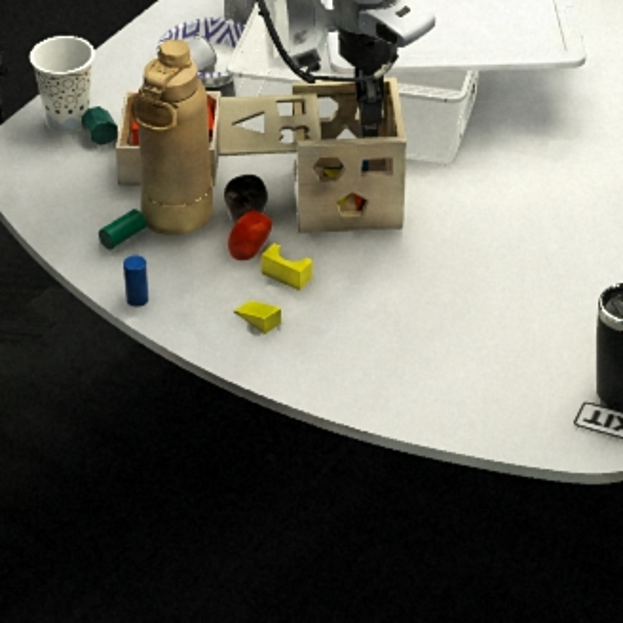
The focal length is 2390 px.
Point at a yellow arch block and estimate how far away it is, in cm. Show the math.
Location: (302, 268)
Edge pixels: (262, 256), (311, 278)
Apparent size = √((311 - 262)² + (278 - 256)²) = 54 px
Physical size ≈ 6.8 cm
Distance = focal length · physical size / apparent size = 2390 · 6.8 / 54 = 301.0 cm
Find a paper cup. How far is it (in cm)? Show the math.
Location: (67, 61)
Edge pixels: (62, 36), (62, 134)
Apparent size = 134 - 36 = 98 px
Physical size ≈ 13.6 cm
Distance = focal length · physical size / apparent size = 2390 · 13.6 / 98 = 331.7 cm
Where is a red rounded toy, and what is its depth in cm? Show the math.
Location: (251, 232)
Edge pixels: (237, 260), (260, 212)
Apparent size = √((260 - 237)² + (260 - 212)²) = 53 px
Physical size ≈ 6.8 cm
Distance = focal length · physical size / apparent size = 2390 · 6.8 / 53 = 306.6 cm
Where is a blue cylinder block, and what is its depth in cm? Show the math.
Location: (133, 283)
Edge pixels: (135, 254), (135, 307)
Apparent size = 307 - 254 = 53 px
Physical size ≈ 6.9 cm
Distance = focal length · physical size / apparent size = 2390 · 6.9 / 53 = 311.2 cm
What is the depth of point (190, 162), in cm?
305.1
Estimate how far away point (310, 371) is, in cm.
289.8
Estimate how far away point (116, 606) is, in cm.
353.5
